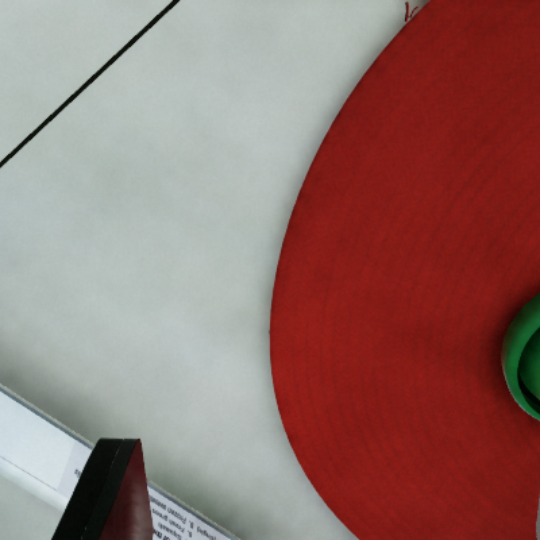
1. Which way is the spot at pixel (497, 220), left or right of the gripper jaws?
right
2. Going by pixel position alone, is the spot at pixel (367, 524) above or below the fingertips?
below
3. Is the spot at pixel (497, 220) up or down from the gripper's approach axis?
down
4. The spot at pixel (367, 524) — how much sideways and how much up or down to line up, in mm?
right by 7, then down by 174
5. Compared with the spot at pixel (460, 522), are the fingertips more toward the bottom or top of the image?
top
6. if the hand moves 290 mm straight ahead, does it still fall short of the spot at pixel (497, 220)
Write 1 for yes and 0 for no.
0
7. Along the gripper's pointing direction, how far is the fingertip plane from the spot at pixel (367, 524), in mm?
163
